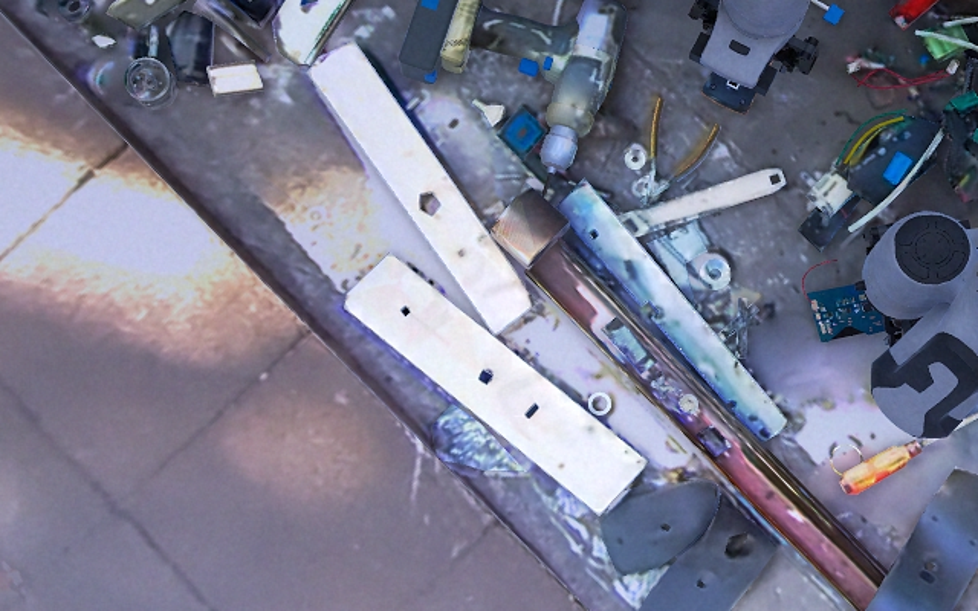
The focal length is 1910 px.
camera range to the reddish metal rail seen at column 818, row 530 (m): 2.13
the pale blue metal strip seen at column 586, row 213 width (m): 0.04
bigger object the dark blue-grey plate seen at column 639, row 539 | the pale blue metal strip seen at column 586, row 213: pale blue metal strip
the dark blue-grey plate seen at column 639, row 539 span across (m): 0.09
